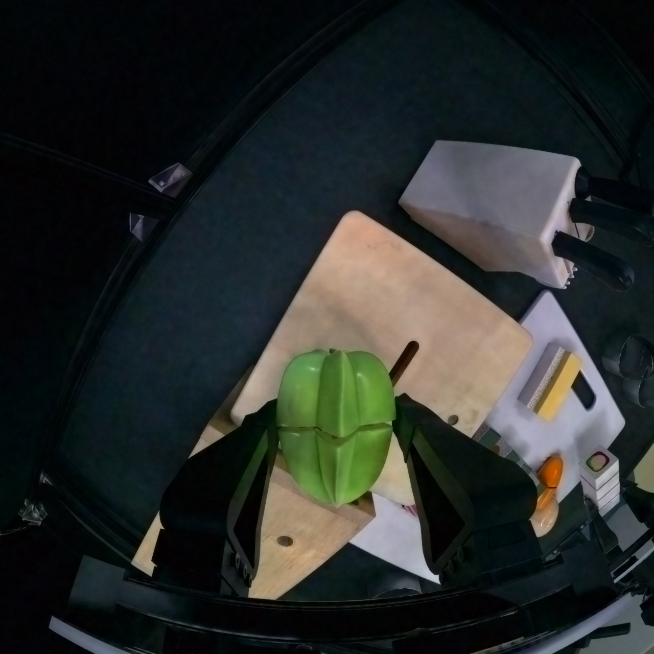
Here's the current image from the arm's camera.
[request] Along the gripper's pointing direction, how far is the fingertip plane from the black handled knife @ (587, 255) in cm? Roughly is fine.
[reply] about 3 cm
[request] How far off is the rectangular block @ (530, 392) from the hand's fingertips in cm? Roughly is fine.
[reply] about 25 cm
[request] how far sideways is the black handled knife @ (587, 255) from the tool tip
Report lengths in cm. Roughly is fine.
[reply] right: 14 cm
